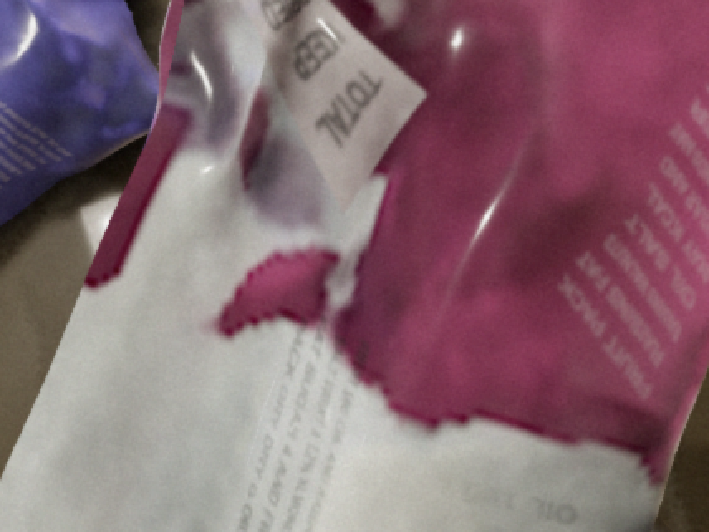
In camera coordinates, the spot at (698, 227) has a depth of 0.103 meters.
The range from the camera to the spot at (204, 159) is 0.103 meters.
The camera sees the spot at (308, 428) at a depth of 0.106 meters.
